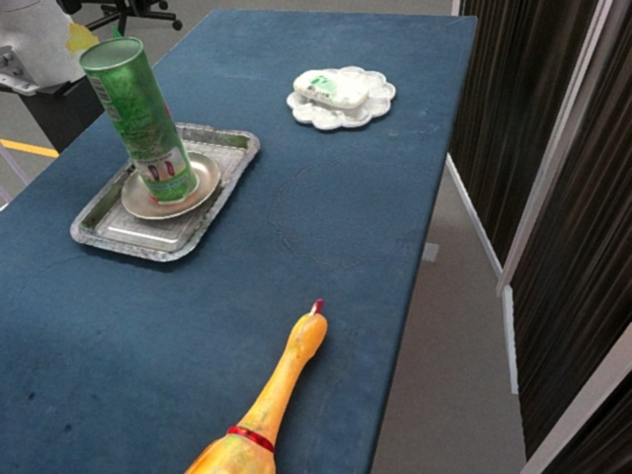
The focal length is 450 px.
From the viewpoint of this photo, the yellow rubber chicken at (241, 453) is 350 millimeters away.
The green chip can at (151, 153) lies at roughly 555 millimeters from the camera.
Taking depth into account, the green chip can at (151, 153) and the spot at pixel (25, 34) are 489 millimeters apart.
